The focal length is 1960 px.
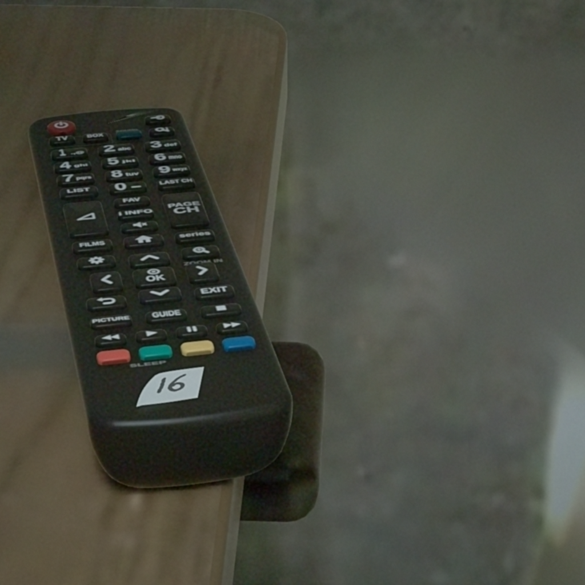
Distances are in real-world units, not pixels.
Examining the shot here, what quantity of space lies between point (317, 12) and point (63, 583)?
0.333m

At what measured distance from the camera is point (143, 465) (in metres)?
0.420

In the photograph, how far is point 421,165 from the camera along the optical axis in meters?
0.721

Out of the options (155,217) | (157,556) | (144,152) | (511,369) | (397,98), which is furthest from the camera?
(511,369)

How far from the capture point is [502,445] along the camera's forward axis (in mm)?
787

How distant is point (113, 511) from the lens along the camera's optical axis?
16.74 inches

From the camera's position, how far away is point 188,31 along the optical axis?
2.138 ft

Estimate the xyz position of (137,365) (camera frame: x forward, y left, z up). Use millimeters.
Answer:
(434, 34, -16)

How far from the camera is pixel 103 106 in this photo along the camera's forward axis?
60.2 cm

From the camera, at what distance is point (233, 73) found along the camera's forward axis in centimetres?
62.3

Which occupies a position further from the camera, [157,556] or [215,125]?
[215,125]

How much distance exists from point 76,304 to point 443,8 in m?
0.271

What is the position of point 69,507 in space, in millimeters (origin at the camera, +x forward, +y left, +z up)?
(426, 48, -47)

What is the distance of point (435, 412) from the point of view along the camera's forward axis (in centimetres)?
78.0

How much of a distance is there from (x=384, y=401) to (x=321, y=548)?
8.0 centimetres

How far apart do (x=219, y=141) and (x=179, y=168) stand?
5.9 centimetres

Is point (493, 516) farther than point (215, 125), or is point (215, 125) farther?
point (493, 516)
